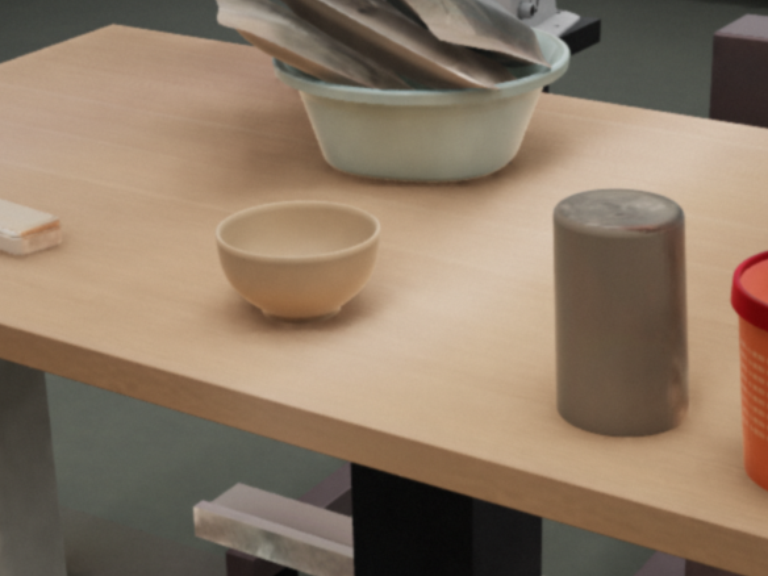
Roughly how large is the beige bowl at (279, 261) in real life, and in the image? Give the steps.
True size: about 9.3 cm
Edge pixels: (219, 262), (376, 262)
Apparent size = 376 - 219 = 157 px
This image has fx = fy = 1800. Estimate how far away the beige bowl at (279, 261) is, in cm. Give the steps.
Distance from the camera = focal length * true size / apparent size = 1800 * 9.3 / 157 = 106.6 cm
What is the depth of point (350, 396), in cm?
99.9
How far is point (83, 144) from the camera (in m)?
1.433
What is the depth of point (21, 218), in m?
1.220
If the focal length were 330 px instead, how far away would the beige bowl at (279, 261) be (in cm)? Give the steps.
Distance from the camera = focal length * true size / apparent size = 330 * 9.3 / 157 = 19.5 cm
